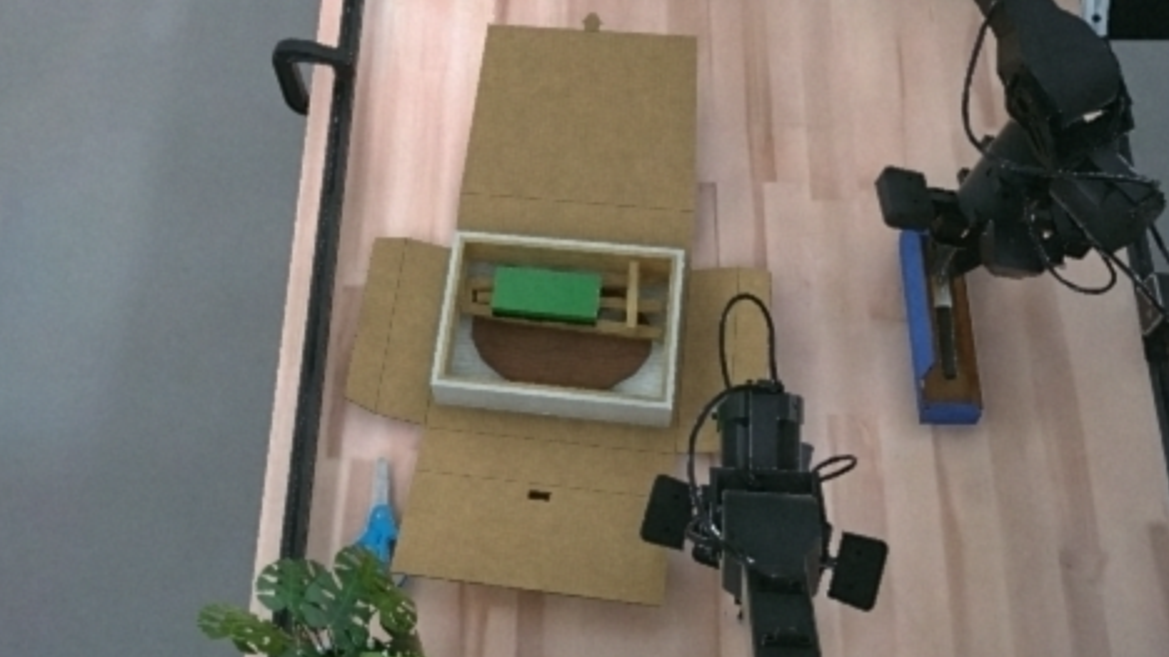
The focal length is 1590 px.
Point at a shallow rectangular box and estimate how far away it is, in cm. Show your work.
Location: (455, 353)
Edge pixels: (442, 318), (676, 338)
Apparent size = sqrt((676 - 442)^2 + (338 - 318)^2) = 235 px
Physical size: about 20.6 cm
Distance = focal length * physical size / apparent size = 1590 * 20.6 / 235 = 139.4 cm
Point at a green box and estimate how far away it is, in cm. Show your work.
Location: (565, 293)
Edge pixels: (494, 290), (599, 301)
Apparent size = sqrt((599 - 494)^2 + (301 - 290)^2) = 106 px
Physical size: about 9.4 cm
Distance = focal length * physical size / apparent size = 1590 * 9.4 / 106 = 141.0 cm
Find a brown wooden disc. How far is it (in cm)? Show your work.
Location: (525, 355)
Edge pixels: (474, 346), (639, 368)
Apparent size = sqrt((639 - 474)^2 + (368 - 346)^2) = 166 px
Physical size: about 14.8 cm
Distance = focal length * physical size / apparent size = 1590 * 14.8 / 166 = 141.8 cm
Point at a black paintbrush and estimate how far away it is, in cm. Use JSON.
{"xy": [937, 283], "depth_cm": 138.3}
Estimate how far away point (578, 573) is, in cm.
128.4
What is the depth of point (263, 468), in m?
2.309
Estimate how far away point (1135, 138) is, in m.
2.412
